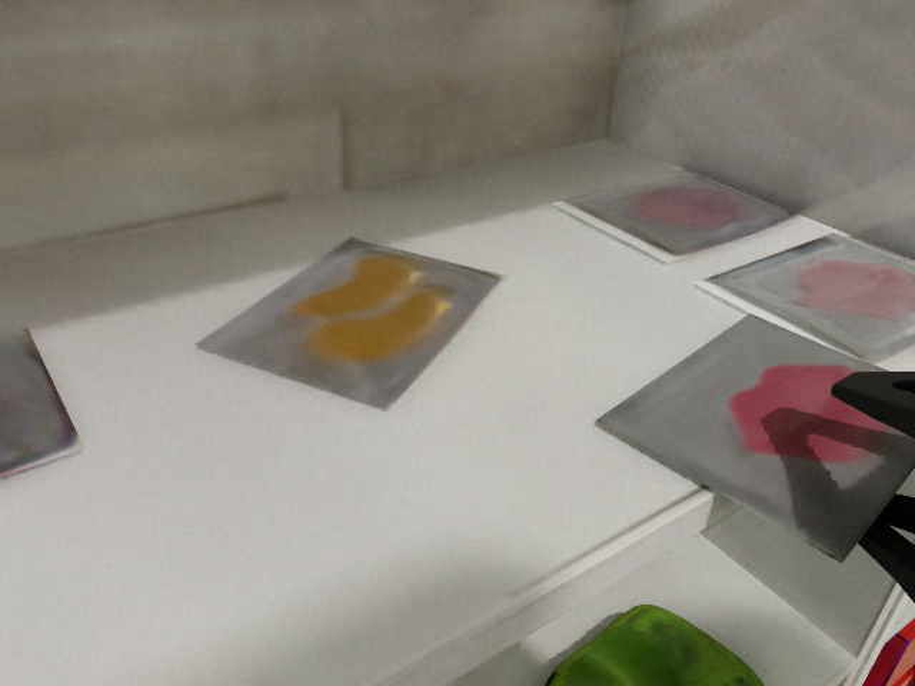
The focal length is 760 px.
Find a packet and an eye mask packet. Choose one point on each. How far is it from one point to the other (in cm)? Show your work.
Packet: at (758, 430), depth ≈ 25.3 cm
Eye mask packet: at (393, 302), depth ≈ 31.5 cm
Offset in the image plane ≈ 13.4 cm
Depth offset = 31.5 - 25.3 = 6.2 cm
Total distance = √(offset in the image plane² + depth offset²) = √(13.4² + 6.2²) = 14.8 cm
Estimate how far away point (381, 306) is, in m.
0.312
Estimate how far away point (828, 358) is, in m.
0.295
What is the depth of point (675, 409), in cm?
26.3
